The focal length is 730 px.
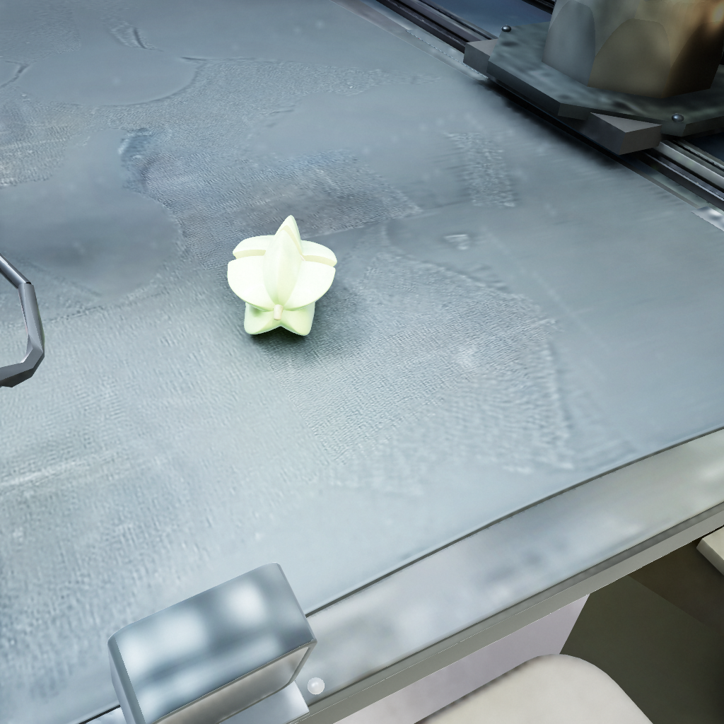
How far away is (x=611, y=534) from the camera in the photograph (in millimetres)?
277

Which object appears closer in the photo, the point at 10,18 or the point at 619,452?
the point at 619,452

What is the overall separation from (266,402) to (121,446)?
0.06m

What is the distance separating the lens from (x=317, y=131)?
1.723 feet

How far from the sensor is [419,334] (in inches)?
14.09

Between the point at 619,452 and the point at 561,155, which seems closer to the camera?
the point at 619,452

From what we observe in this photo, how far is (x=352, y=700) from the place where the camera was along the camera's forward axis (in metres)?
0.24

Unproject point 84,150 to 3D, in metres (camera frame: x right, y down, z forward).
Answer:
(-0.182, -0.138, 0.478)

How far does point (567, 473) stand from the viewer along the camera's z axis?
297 mm

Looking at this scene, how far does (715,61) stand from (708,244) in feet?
0.58

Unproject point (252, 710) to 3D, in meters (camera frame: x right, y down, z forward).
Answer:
(-0.033, 0.104, 0.218)

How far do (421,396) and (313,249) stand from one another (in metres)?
0.09

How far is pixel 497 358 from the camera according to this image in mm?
349

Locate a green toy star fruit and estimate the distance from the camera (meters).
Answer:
(269, 299), 0.323 meters

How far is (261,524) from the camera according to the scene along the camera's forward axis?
26.8cm

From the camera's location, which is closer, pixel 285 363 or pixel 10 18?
pixel 285 363

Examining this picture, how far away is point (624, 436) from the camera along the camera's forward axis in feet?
1.03

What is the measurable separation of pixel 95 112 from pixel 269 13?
27.9cm
